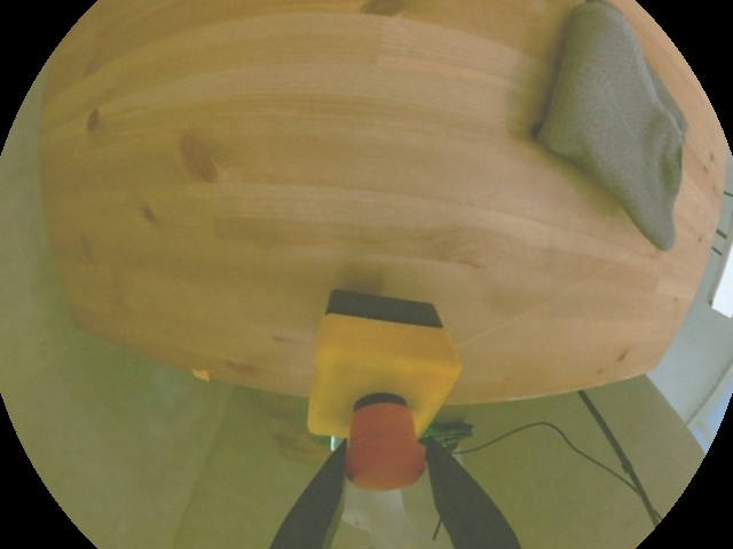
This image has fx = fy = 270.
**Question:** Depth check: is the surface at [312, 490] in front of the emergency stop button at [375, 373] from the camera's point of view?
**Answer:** yes

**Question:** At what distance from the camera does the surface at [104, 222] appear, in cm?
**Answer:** Approximately 18.7 centimetres.

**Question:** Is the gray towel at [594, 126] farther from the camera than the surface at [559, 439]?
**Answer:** no

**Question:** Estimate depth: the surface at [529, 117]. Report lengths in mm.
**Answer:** I'd say 156 millimetres.

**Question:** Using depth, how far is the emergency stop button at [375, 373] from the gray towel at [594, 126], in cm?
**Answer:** I'd say 20.7 centimetres.

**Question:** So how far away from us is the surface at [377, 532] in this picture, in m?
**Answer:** Maybe 0.252 metres.

